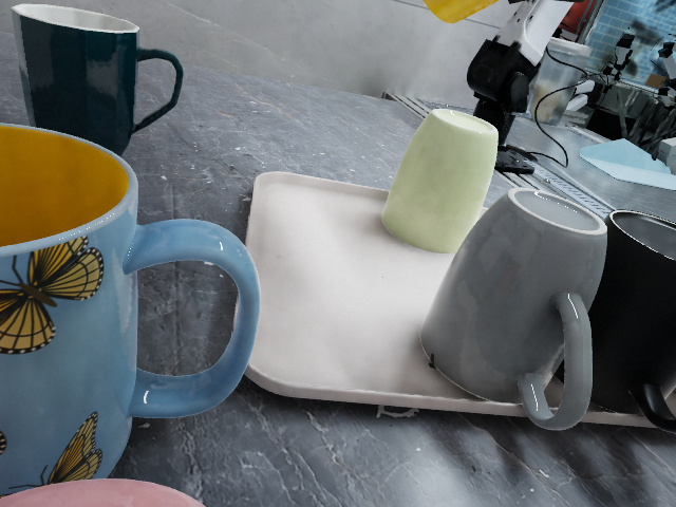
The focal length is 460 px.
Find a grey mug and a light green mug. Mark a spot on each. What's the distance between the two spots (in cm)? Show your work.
Grey mug: at (515, 346), depth ~ 23.9 cm
Light green mug: at (463, 147), depth ~ 35.8 cm
Offset across the image ~ 13.1 cm
Depth offset = 35.8 - 23.9 = 11.9 cm
Straight-line distance = sqrt(offset across the image**2 + depth offset**2) = sqrt(13.1**2 + 11.9**2) = 17.7 cm
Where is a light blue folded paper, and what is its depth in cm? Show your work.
Pixel: (630, 167)
Edges: (597, 144), (670, 190)
Size in pixels = sqrt((670 - 597)**2 + (190 - 144)**2) = 86 px
True size ~ 15.2 cm
Distance from the camera = focal length * true size / size in pixels = 460 * 15.2 / 86 = 81.3 cm
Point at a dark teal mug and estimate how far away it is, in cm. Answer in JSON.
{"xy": [86, 55], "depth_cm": 33.4}
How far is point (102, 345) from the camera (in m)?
0.138
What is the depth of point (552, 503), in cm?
21.8
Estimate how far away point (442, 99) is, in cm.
105.7
